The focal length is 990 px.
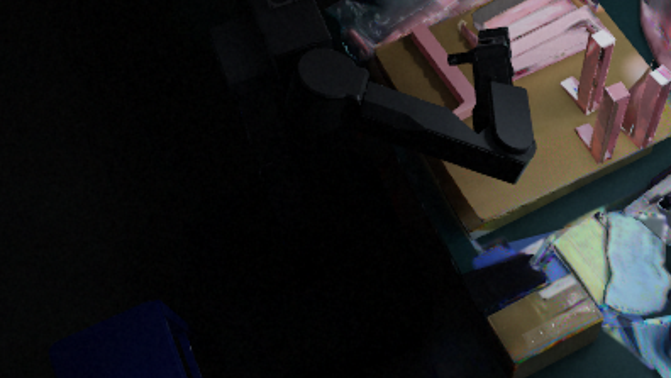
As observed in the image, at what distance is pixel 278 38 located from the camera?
1835mm

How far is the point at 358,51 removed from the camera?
8.422 feet

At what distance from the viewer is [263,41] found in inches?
76.65

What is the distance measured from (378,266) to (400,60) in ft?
2.238

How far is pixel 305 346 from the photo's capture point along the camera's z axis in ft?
9.083

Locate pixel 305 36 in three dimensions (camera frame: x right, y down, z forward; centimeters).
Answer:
(-5.5, -28.4, 183.1)

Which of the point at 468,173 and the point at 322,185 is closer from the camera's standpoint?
the point at 468,173

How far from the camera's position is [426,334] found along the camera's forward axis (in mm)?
2936

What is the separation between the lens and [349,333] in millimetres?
2773

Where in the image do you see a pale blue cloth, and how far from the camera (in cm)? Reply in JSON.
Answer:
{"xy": [631, 292], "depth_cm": 217.1}

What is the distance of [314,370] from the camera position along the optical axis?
109.56 inches

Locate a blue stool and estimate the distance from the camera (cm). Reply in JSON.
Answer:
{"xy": [116, 370], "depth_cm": 256.7}

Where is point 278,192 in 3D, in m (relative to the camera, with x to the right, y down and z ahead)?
(-0.134, 0.007, 2.367)

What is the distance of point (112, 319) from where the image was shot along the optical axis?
2633 mm

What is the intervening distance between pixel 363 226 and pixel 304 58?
118.4 centimetres

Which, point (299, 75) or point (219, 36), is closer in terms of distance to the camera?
point (299, 75)

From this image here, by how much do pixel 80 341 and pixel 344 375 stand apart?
0.759 meters

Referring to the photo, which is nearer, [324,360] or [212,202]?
[324,360]

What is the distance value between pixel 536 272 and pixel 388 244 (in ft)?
2.369
